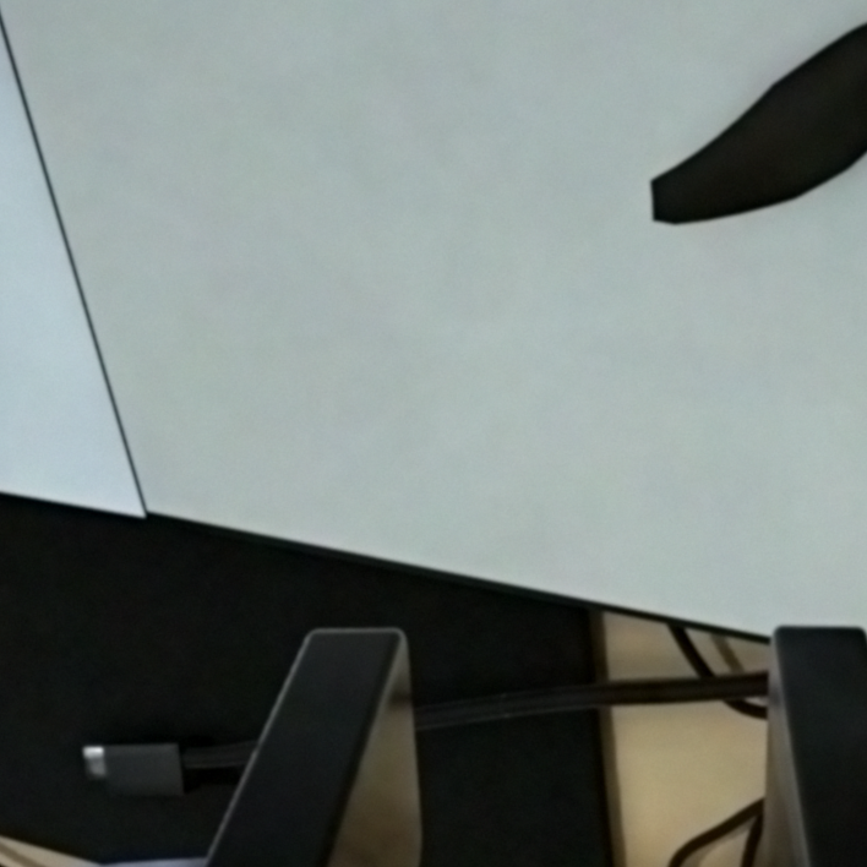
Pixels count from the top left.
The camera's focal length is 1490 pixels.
Q: Along the hand's own axes, what displacement gets it to the surface at (659,102) (millimeters)?
A: Right: 6 millimetres, then up: 37 millimetres, then forward: 79 millimetres
Q: How much further along its pointing direction must the tool tip go to reach the level of the surface at (59,359) (millimeters)?
A: Approximately 129 millimetres
Q: gripper to the surface at (59,359): go left or go right?
A: Left
